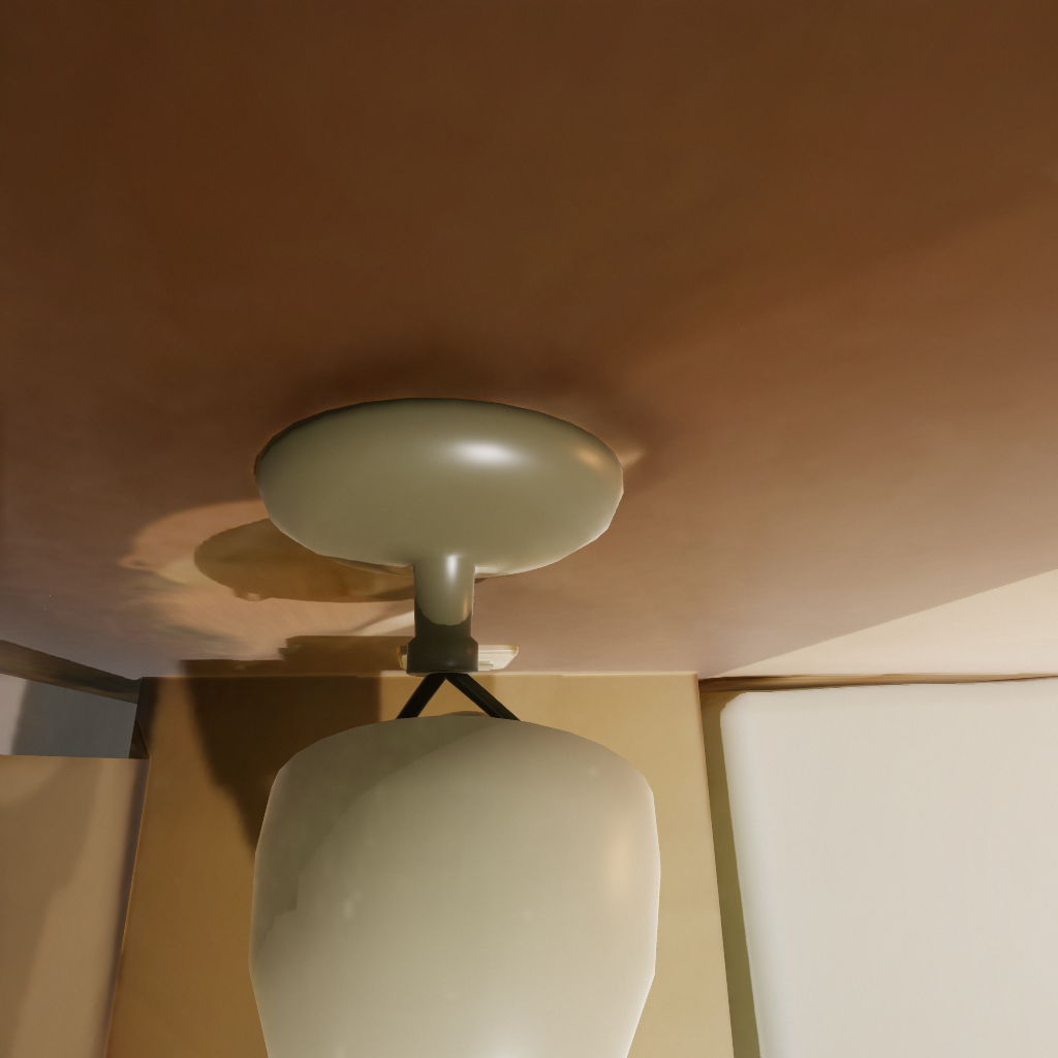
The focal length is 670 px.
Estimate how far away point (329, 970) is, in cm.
13.7
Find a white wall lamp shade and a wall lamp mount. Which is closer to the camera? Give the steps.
White wall lamp shade: at (394, 880), depth ≈ 14.0 cm
Wall lamp mount: at (506, 507), depth ≈ 17.1 cm
Depths: 14.0 < 17.1
Answer: white wall lamp shade
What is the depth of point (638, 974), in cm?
15.4
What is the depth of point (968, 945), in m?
0.602
